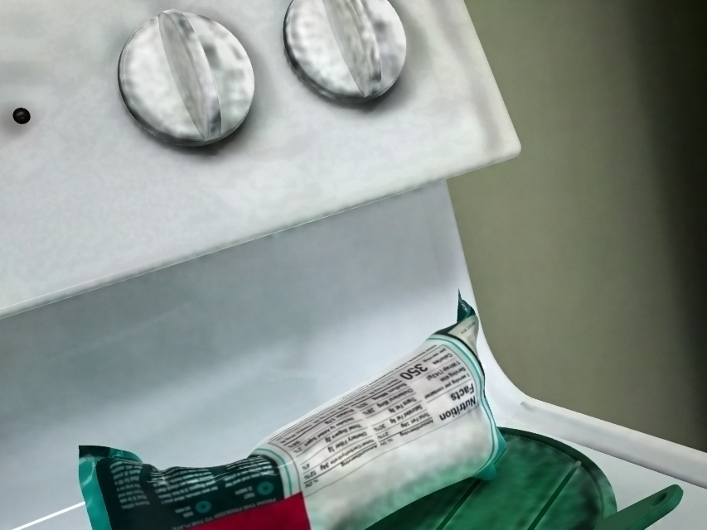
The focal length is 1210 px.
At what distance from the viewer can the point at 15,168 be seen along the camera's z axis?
433 mm

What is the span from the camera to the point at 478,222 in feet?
2.349

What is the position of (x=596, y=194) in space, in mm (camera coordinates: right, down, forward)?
(151, -44, 757)

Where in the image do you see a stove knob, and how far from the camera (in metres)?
(172,99), 0.454 metres

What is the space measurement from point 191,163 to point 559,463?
0.178 meters

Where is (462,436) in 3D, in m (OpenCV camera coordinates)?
(0.036, 0.058, 0.409)

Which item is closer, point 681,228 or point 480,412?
point 480,412

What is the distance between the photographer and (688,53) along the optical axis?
0.782 m

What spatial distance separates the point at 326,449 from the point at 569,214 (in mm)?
405

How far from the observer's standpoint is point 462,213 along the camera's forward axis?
27.95 inches

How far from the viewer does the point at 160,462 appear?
513 mm

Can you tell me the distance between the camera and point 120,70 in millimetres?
451

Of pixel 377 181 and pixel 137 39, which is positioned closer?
pixel 137 39

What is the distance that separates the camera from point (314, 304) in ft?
1.790

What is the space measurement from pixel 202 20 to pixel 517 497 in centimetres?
21.5

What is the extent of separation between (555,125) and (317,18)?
286 mm

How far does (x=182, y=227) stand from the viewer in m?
0.453

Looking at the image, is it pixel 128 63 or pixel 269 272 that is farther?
pixel 269 272
